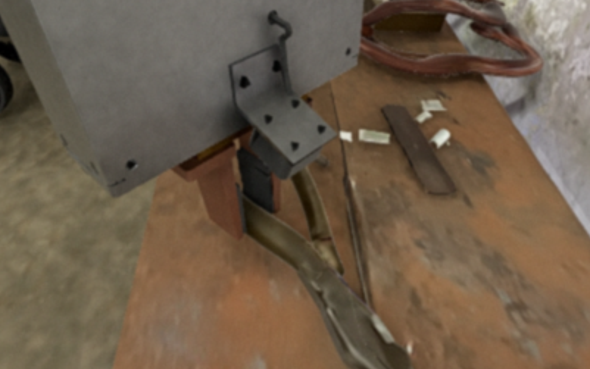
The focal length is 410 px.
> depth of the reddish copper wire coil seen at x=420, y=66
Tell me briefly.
0.443 meters or so.
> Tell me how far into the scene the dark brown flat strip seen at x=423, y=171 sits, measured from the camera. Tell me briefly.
The dark brown flat strip seen at x=423, y=171 sits about 0.359 meters away.
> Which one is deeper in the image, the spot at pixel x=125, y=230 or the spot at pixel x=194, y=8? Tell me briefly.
That would be the spot at pixel x=125, y=230.
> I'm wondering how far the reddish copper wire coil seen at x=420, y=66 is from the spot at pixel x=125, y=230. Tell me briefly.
Straight line: 0.665 meters.
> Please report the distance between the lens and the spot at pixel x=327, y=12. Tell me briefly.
0.186 meters from the camera.
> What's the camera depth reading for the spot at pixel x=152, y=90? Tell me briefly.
It's roughly 0.137 meters from the lens.
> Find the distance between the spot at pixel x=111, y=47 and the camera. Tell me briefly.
Estimated at 0.121 meters.
